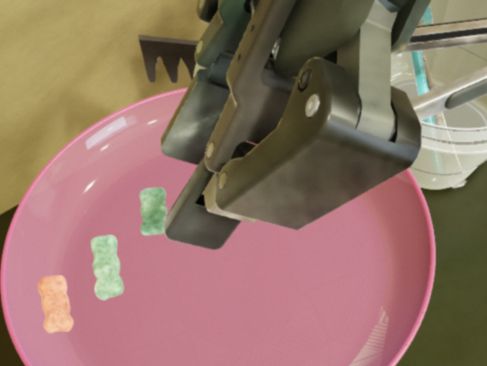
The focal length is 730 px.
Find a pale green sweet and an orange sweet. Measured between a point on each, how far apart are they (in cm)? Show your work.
Pale green sweet: pixel (108, 273), depth ~ 32.3 cm
Orange sweet: pixel (57, 286), depth ~ 31.9 cm
Gap across the image ~ 2.2 cm
Depth gap = 32.3 - 31.9 = 0.4 cm
Distance = sqrt(gap across the image**2 + depth gap**2) = sqrt(2.2**2 + 0.4**2) = 2.2 cm
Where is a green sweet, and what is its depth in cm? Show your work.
Position in the image: (150, 209)
Edges: (141, 211), (167, 210)
Size in the image = sqrt((167 - 141)**2 + (211 - 210)**2) = 26 px
Physical size ~ 1.2 cm
Depth = focal length * physical size / size in the image = 730 * 1.2 / 26 = 33.7 cm
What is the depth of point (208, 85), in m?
0.253
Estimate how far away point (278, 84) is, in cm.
20.8
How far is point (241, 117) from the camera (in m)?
0.208
